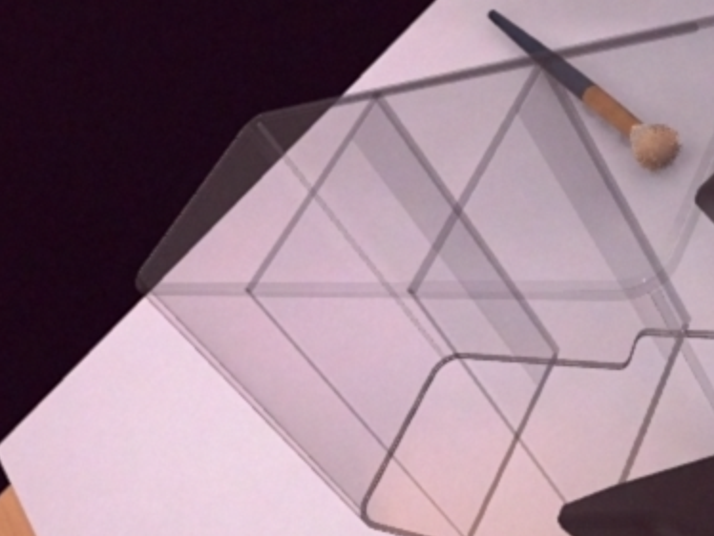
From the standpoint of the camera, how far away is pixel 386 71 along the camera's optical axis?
0.446m

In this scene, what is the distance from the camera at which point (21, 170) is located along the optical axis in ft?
3.845

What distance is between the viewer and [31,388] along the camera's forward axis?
1.277 m

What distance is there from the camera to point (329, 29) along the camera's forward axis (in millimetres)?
1358

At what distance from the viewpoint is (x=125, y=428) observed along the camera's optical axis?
35.7 cm

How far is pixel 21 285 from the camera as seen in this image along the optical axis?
124.5 centimetres

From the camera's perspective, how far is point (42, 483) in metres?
0.362

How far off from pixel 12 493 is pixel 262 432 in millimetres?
173

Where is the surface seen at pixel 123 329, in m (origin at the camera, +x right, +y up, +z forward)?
(-0.108, -0.028, 0.417)

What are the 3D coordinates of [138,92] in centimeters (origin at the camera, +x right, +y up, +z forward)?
(-29.4, 23.5, 123.6)

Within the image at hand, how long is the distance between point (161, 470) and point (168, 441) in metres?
0.013

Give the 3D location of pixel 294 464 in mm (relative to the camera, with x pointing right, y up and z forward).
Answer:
(-20, -62, 286)

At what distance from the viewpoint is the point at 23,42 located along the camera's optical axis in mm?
1119

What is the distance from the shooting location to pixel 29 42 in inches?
44.23

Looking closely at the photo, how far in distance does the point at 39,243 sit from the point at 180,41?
0.333 meters
